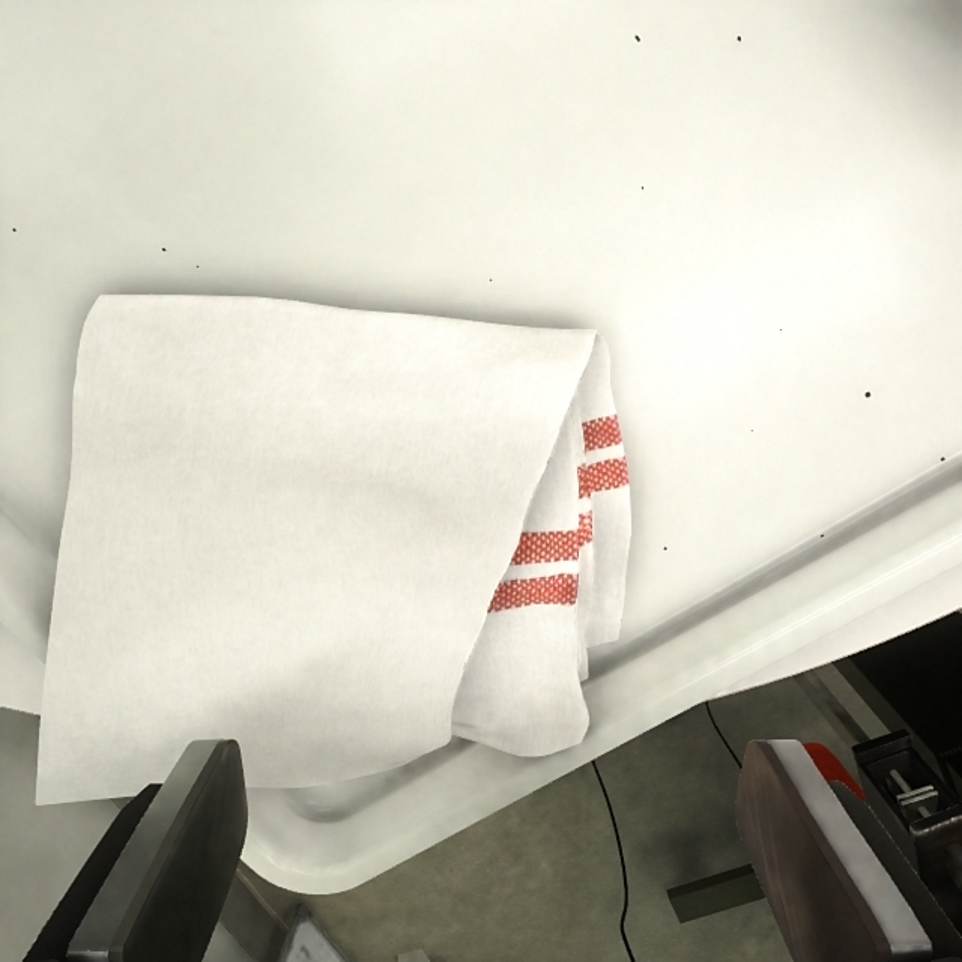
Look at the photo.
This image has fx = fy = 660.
Operator: What vertical correction in the tool frame aligns the tool tip with the spot at pixel x=677, y=155, in cm? No need to be exact. Format: JSON Count up as positive.
Robot: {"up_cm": 11}
Operator: I need the approach-axis distance from the fingertips to the spot at pixel x=837, y=382. (Unit: cm) No need to be exact. Format: JSON
Robot: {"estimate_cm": 11}
Operator: Which side would I find the spot at pixel x=677, y=155 on relative to my fingers, left or right? Format: JSON
Robot: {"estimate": "right"}
Operator: Relative to the gripper, how far over to the left or right is the spot at pixel x=98, y=737, in cm? No need to be exact. Format: JSON Use signs: + is right.
Robot: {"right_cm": -12}
Operator: Does the spot at pixel x=837, y=382 appear on the right-hand side relative to the gripper? Format: JSON
Robot: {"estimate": true}
Operator: how much further does the gripper need to advance to be level with the spot at pixel x=98, y=737
(Unit: cm) No need to be exact. Format: JSON
Robot: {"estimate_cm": 7}
